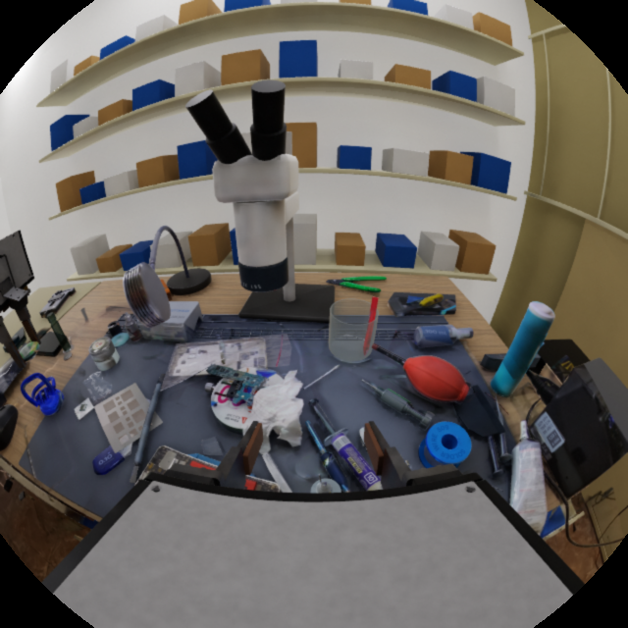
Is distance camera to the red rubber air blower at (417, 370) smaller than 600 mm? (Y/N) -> Y
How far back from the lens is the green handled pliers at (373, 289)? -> about 570 mm
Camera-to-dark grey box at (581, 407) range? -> about 177 mm
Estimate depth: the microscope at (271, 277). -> about 300 mm
